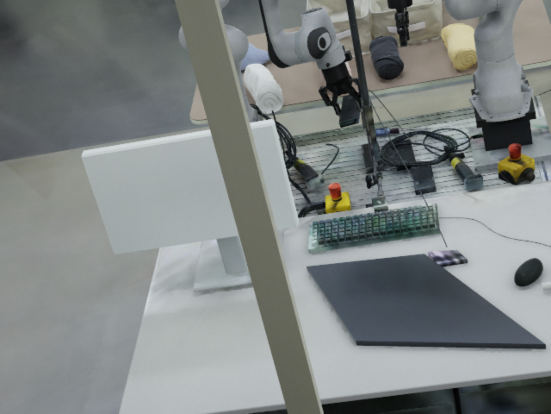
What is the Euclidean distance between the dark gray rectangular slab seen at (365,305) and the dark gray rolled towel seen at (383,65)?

1.10 meters

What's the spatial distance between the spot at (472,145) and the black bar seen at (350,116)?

Around 0.38 meters, point to point.

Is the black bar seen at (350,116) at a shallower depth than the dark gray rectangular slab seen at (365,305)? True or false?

false

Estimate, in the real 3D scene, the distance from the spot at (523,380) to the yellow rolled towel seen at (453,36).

It's about 1.23 meters.

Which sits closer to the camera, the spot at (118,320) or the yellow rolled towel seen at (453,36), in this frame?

It looks like the yellow rolled towel seen at (453,36) is nearer.

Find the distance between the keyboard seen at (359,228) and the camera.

Roughly 3.47 meters.

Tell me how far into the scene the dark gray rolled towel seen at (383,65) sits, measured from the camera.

Roughly 4.00 meters.

